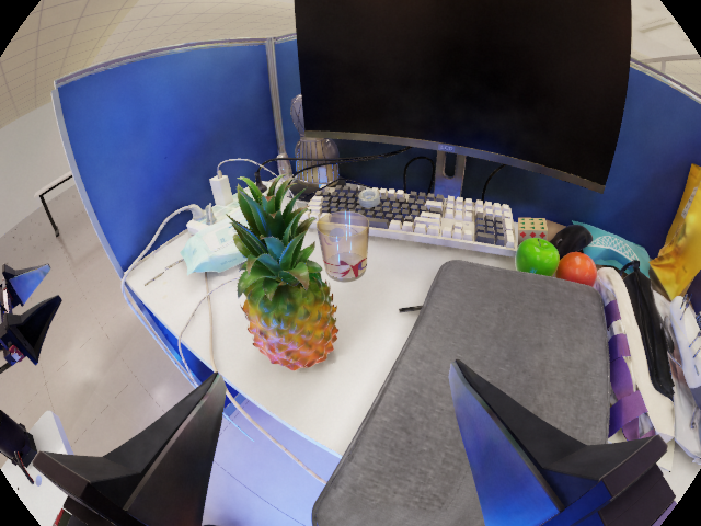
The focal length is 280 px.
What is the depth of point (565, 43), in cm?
24.1
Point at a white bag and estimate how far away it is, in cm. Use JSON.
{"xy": [625, 384], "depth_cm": 20.3}
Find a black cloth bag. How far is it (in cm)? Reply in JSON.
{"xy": [654, 319], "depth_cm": 24.4}
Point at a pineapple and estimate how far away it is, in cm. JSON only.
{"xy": [285, 289], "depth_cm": 26.7}
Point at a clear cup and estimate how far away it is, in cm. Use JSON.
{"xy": [345, 254], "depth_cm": 40.7}
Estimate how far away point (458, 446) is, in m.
0.22
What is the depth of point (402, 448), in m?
0.22
